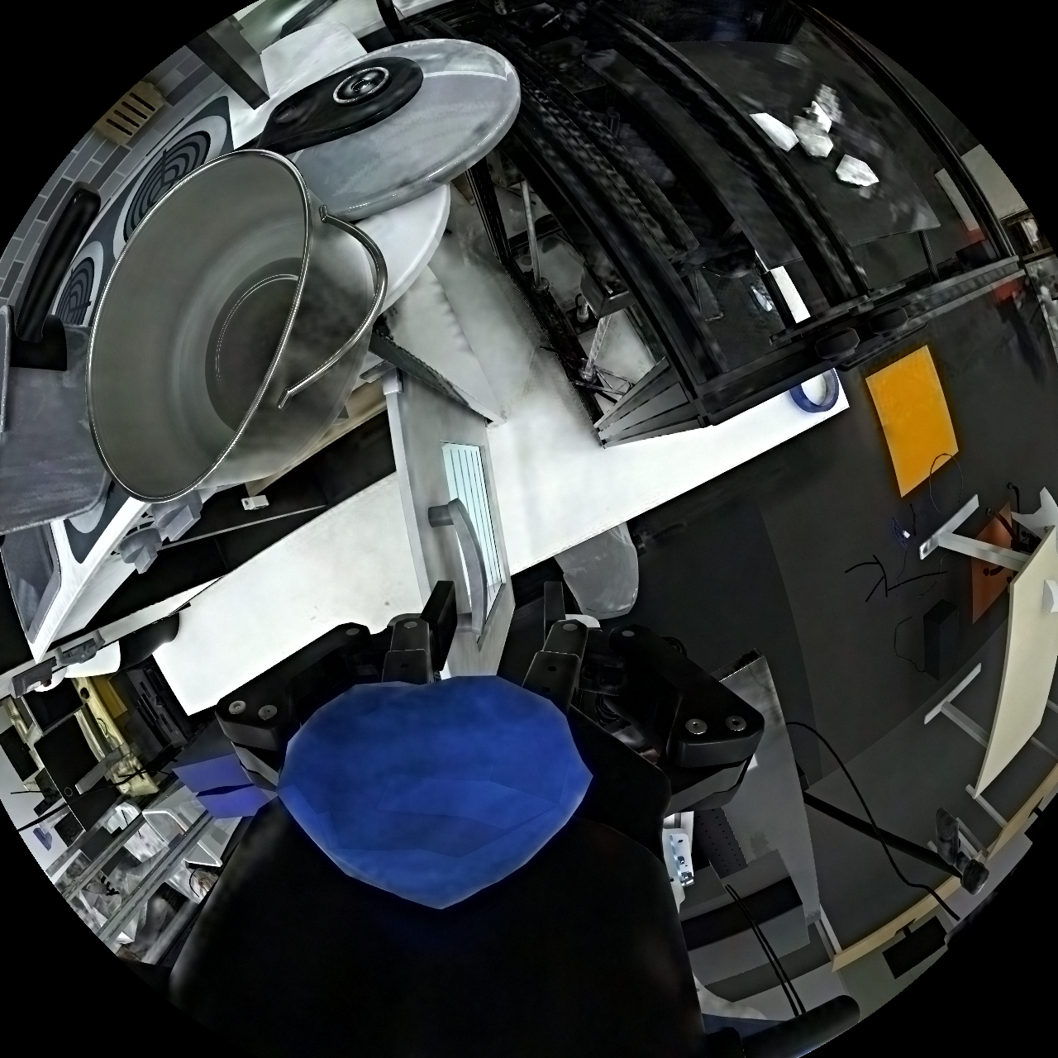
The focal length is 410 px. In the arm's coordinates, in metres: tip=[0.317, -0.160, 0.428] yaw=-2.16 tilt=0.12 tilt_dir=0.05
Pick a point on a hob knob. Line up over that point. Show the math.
Hob knob: at (141, 545)
Going straight down, the gripper lands at: (542, 496)
Offset right in the picture ≈ -0.282 m
Offset up in the picture ≈ 0.012 m (measured in the arm's xy plane; from this camera angle, the point appears below the landing spot)
Picture right, in the arm's axes = (cos(yaw), sin(yaw)) = (cos(-2.16), sin(-2.16)) = (-0.556, -0.831)
Picture up, in the arm's axes = (-sin(yaw), cos(yaw)) = (0.831, -0.556)
Move = offset right · picture right + offset up · picture up = -0.282 · (-0.556, -0.831) + 0.012 · (0.831, -0.556) = (0.167, 0.228) m
Target = tip + move = (0.317, -0.160) + (0.167, 0.228) = (0.484, 0.068) m
Distance to move = √(0.167² + 0.228²) = 0.283 m
Lined up before moving (within 0.02 m)? 0.283 ≥ 0.02, so no
